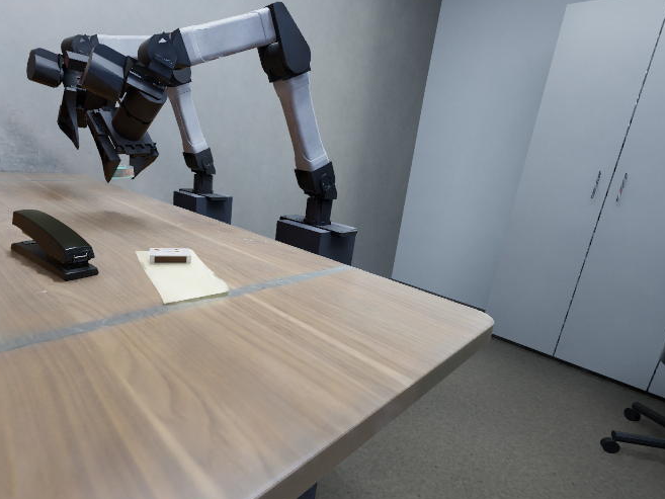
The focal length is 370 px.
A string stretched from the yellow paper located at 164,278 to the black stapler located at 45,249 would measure 14.1cm.
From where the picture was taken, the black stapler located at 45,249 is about 39.4cm away.
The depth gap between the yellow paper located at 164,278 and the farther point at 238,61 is 131.2cm.
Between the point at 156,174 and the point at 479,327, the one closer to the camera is the point at 479,327.
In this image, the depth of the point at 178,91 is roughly 101.1cm.
